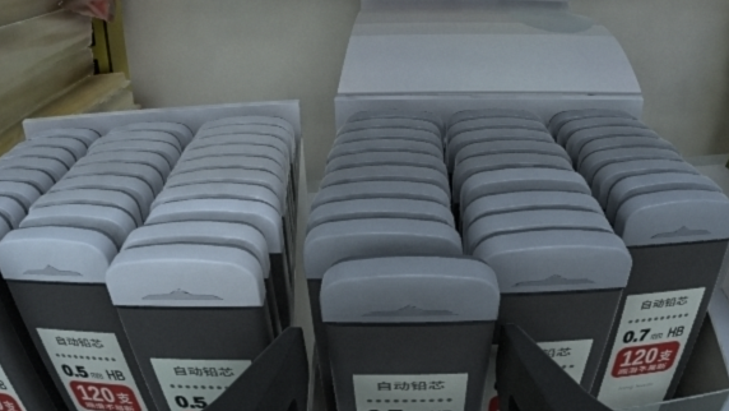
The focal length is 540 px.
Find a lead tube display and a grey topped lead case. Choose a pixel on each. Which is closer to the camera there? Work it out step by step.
Lead tube display: pixel (432, 4), depth ≈ 26.0 cm
Grey topped lead case: pixel (417, 337), depth ≈ 9.8 cm
Depths: 9.8 < 26.0
Answer: grey topped lead case
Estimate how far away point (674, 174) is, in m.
0.126
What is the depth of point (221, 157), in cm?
14.1
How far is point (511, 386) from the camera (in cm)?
9.1
